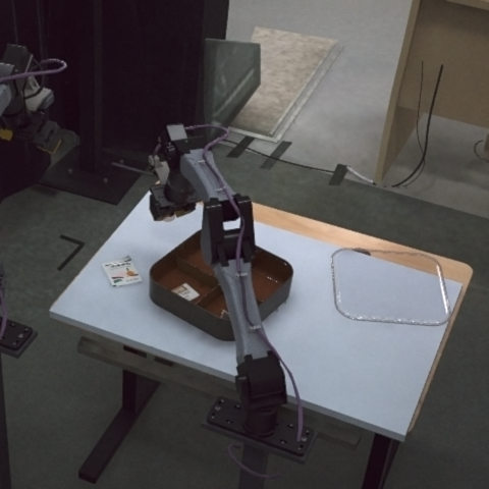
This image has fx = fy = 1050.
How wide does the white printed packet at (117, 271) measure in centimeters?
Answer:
roughly 7 centimetres
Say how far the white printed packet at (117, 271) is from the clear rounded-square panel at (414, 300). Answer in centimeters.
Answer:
approx 67 centimetres
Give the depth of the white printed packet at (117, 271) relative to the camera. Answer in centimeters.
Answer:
Somewhere near 237 centimetres.
